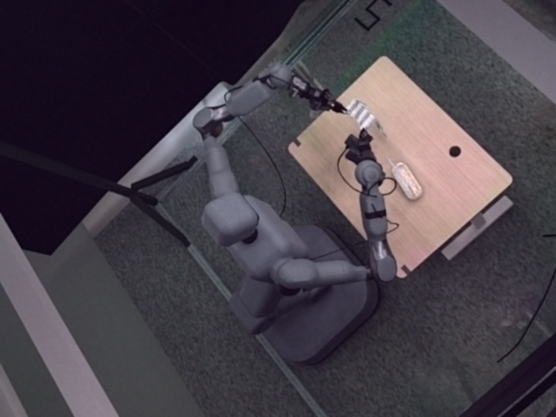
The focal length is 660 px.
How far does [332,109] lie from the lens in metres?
2.650

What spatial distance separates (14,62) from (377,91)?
5.269ft

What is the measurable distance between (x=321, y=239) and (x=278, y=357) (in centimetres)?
69.1

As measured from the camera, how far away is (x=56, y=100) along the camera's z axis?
10.702 feet

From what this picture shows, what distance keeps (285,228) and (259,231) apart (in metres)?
0.151

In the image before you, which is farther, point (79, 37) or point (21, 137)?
point (21, 137)

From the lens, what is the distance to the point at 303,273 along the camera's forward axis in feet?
7.646

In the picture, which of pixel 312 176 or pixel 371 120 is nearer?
pixel 371 120

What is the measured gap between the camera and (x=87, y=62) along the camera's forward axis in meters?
3.166

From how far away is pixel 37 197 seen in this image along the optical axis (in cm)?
371.5

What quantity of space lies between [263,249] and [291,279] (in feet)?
0.501

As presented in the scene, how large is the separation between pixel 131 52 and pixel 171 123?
23.76 inches

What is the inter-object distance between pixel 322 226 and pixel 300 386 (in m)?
0.827

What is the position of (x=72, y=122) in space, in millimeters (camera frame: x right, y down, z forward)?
(-1062, -442, 3431)

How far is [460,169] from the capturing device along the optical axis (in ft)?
8.851

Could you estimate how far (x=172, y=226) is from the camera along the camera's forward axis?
12.387ft

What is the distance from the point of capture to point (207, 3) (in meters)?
3.347

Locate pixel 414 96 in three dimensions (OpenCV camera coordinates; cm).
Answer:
(58.0, -47.6, 283.1)

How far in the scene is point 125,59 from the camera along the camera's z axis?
3346 millimetres

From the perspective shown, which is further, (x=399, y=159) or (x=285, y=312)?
(x=285, y=312)

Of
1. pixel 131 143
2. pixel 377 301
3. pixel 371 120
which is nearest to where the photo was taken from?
pixel 371 120

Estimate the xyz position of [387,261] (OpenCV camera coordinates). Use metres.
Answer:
(0.395, 0.191, 2.396)

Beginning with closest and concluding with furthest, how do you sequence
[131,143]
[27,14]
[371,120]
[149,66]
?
[371,120], [27,14], [149,66], [131,143]
